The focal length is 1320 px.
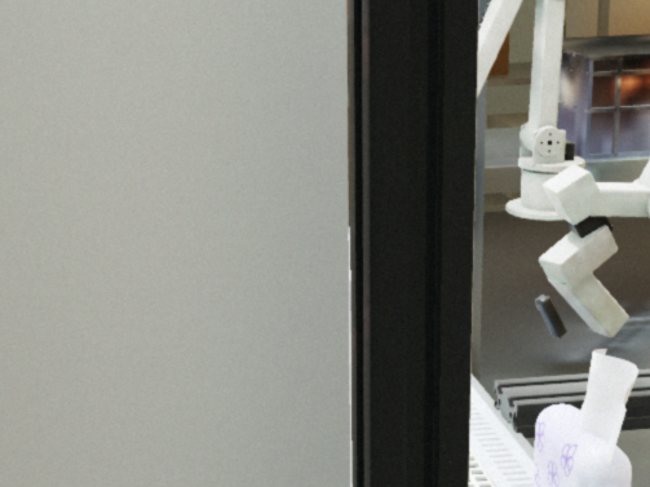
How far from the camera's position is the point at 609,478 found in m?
0.792

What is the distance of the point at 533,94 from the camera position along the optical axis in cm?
168.4

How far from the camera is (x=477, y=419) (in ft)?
3.615

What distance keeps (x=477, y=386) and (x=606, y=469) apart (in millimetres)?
385

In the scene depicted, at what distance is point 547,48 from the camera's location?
5.398 ft

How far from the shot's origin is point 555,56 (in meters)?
1.649

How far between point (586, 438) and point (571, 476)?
25 mm

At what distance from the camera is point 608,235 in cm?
106.2

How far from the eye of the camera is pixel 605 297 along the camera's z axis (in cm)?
107.4

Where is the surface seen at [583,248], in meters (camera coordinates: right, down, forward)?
(0.202, 0.005, 1.053)

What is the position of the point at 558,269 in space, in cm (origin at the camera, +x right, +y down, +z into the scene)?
(18.3, 2.1, 105.0)

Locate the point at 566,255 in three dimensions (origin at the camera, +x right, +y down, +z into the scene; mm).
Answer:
(189, 10, 1052)

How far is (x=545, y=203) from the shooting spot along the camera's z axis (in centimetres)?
168.1

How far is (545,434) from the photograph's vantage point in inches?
33.73
